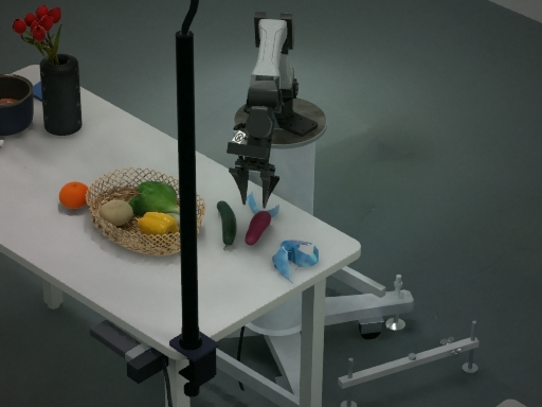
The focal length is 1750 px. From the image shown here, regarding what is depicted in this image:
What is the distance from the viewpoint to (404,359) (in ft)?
15.49

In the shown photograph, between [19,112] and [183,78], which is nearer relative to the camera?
[183,78]

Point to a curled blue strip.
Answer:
(282,260)

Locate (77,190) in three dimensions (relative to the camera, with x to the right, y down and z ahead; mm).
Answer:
(-458, -31, 4145)

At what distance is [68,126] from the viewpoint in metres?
4.42

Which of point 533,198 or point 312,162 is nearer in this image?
point 312,162

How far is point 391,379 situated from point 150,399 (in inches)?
26.09

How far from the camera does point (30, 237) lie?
4071 mm

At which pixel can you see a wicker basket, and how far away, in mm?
(133, 240), 3996 mm

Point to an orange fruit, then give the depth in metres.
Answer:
(72, 199), 4.136 metres

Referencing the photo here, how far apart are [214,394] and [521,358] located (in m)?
0.87

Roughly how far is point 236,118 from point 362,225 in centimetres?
100.7

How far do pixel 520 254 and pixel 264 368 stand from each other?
3.110ft

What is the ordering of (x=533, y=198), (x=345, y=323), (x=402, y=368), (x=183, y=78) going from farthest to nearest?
(x=533, y=198)
(x=345, y=323)
(x=402, y=368)
(x=183, y=78)

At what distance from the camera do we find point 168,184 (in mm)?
4162

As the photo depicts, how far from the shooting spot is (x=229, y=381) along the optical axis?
4811mm

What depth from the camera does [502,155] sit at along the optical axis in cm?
577.3

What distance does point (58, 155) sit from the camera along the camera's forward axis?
436.4 cm

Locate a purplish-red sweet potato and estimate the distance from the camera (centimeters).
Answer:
(256, 232), 405.1 centimeters

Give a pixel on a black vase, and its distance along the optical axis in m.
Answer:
(55, 122), 4.414 m

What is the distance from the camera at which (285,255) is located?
3.97 metres

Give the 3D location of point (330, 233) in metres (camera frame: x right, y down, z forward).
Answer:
(0.140, 0.071, 4.097)

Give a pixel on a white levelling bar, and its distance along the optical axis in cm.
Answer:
(468, 344), 478.1 cm
